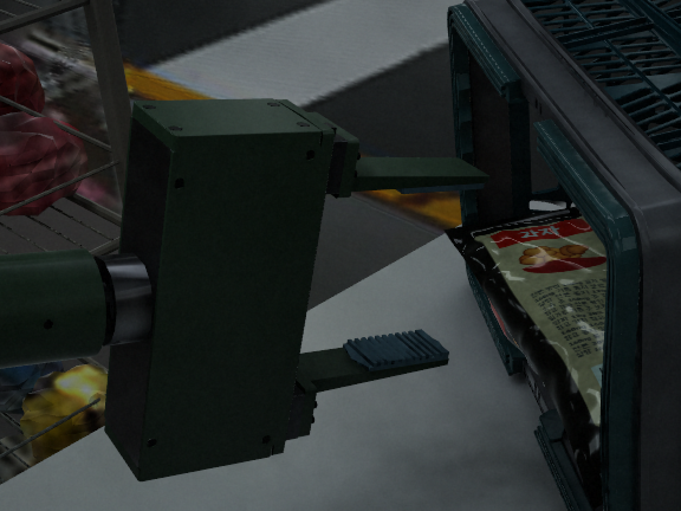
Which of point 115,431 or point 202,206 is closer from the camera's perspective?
point 202,206

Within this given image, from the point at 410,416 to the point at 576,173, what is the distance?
23.2 centimetres

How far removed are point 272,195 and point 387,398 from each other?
24.0cm

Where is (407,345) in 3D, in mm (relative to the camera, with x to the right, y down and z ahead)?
(33, 44, 569)

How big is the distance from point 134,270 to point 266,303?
58 millimetres

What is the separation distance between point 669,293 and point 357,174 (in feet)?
0.46

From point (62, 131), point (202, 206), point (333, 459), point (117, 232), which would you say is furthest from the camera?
point (117, 232)

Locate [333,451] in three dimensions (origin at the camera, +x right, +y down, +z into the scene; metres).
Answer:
(-0.004, 0.106, 0.634)

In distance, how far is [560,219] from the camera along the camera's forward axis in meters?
0.74

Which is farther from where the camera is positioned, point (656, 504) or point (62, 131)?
point (62, 131)

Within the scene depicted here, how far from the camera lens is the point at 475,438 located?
63.6 cm

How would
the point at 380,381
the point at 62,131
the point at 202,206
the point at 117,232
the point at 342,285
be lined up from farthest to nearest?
1. the point at 117,232
2. the point at 342,285
3. the point at 62,131
4. the point at 380,381
5. the point at 202,206

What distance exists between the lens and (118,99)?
43.17 inches

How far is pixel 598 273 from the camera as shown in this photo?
65.2 cm

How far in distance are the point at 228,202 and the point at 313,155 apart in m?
0.04

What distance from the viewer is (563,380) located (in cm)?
59.3

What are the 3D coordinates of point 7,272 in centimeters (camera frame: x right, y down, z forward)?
(-12.4, 0.6, 43.1)

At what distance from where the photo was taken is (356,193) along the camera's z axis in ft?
8.27

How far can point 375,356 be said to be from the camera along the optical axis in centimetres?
55.1

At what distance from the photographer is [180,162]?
0.43m

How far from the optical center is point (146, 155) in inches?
17.84

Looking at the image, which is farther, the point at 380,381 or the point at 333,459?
the point at 380,381

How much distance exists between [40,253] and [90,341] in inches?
1.54
